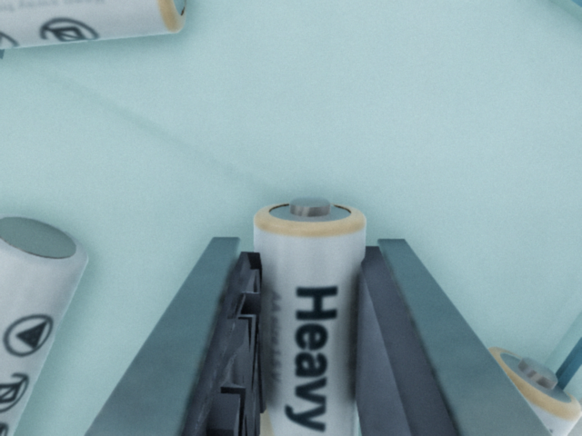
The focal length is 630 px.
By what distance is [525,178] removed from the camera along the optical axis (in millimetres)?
84

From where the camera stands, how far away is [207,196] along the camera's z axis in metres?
0.086

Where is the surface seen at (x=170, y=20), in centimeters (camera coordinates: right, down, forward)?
(-1.4, -2.2, 7.0)

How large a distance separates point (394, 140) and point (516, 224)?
2.1 centimetres

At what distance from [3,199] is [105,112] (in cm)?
1.9

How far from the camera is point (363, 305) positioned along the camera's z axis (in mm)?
73

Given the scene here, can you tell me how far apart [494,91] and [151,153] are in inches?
1.81

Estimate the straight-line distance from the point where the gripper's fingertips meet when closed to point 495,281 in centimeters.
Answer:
2.6

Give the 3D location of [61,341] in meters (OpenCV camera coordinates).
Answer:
(-0.034, 0.018, 0.092)

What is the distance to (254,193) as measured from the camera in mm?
86

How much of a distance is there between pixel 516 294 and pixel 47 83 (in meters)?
0.070

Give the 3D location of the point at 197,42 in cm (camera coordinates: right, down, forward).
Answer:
(-1.2, -2.2, 8.0)

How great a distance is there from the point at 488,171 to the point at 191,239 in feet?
0.136

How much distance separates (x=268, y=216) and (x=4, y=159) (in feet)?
0.125

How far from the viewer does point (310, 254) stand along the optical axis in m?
0.073

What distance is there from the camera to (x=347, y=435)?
0.081 meters

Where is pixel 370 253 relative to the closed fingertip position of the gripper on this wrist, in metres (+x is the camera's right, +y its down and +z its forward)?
(0.008, -0.008, -0.007)

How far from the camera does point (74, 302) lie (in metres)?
0.090

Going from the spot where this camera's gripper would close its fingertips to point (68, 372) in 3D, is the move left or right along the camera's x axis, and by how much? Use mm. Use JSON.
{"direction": "left", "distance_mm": 35}

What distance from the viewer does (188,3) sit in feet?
0.259

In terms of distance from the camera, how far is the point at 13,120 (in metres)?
0.084
